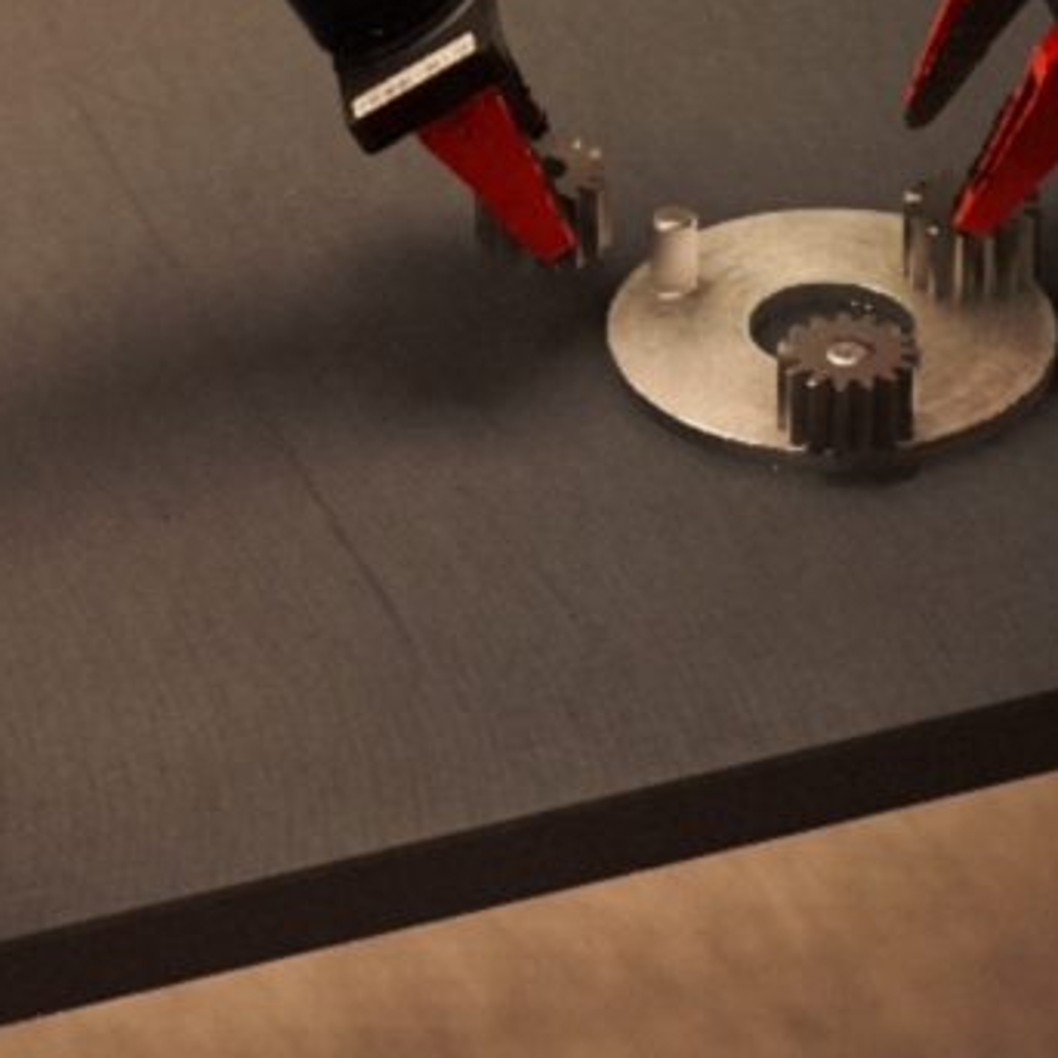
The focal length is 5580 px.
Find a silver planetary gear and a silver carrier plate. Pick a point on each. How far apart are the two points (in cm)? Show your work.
Silver planetary gear: pixel (843, 402), depth ≈ 163.5 cm
Silver carrier plate: pixel (970, 384), depth ≈ 167.9 cm
Difference in the image plane ≈ 4.2 cm
Depth difference = 167.9 - 163.5 = 4.4 cm
Distance = √(difference in the image plane² + depth difference²) = √(4.2² + 4.4²) = 6.1 cm
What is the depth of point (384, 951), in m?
2.889
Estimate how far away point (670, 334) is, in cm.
170.7
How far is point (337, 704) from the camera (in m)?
1.566
